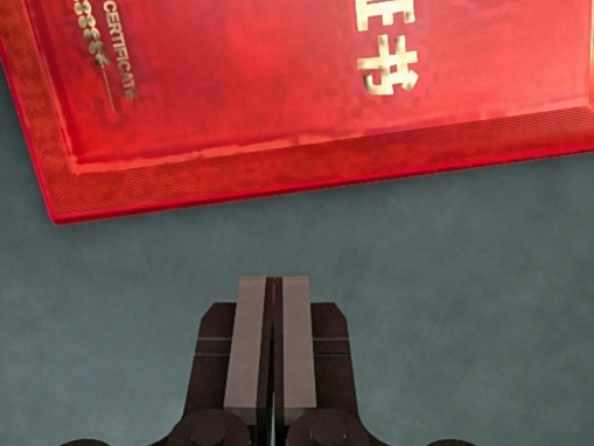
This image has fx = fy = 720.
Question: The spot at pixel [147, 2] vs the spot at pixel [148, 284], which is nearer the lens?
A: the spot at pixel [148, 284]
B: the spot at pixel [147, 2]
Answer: B: the spot at pixel [147, 2]

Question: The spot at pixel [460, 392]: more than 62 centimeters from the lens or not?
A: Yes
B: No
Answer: B: No

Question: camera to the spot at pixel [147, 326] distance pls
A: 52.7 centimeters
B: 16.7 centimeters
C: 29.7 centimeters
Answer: C: 29.7 centimeters

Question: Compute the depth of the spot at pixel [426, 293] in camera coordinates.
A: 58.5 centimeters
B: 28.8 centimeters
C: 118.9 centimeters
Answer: B: 28.8 centimeters

